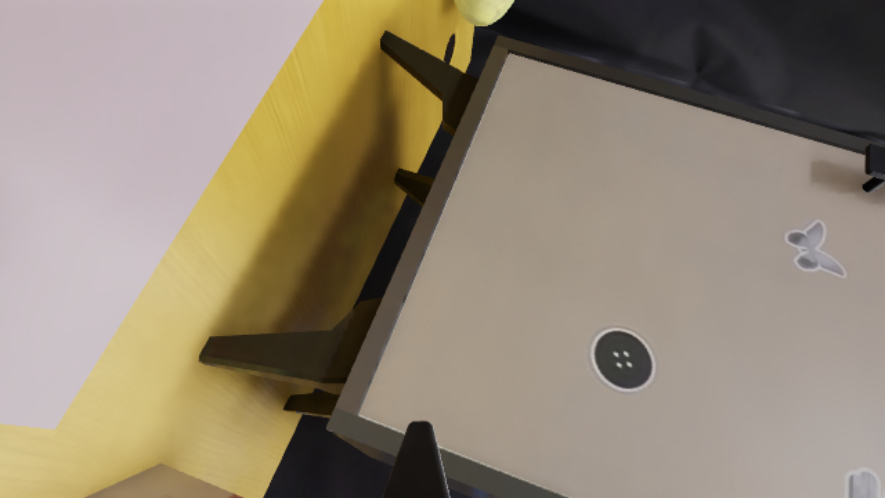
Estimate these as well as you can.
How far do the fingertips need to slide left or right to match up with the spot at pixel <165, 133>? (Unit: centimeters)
left: 9.7 cm
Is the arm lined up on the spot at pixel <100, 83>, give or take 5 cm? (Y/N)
N
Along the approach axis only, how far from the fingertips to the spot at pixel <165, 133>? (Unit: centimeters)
11.0 cm
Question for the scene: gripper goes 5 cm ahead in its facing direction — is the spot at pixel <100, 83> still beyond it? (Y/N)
Y
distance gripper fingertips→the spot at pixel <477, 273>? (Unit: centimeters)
29.6 cm
